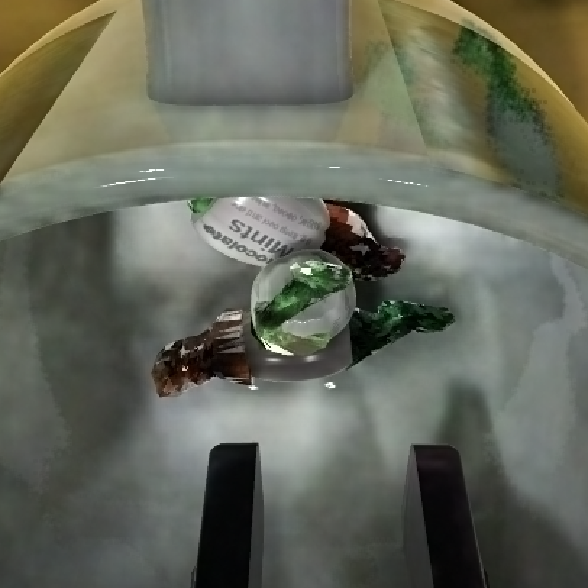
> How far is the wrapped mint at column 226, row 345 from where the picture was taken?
145 mm
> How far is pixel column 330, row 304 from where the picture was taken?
129 mm
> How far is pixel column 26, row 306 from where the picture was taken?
144 mm
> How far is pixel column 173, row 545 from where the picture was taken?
149 mm
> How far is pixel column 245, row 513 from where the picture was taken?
98 mm
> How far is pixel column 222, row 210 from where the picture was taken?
133 mm
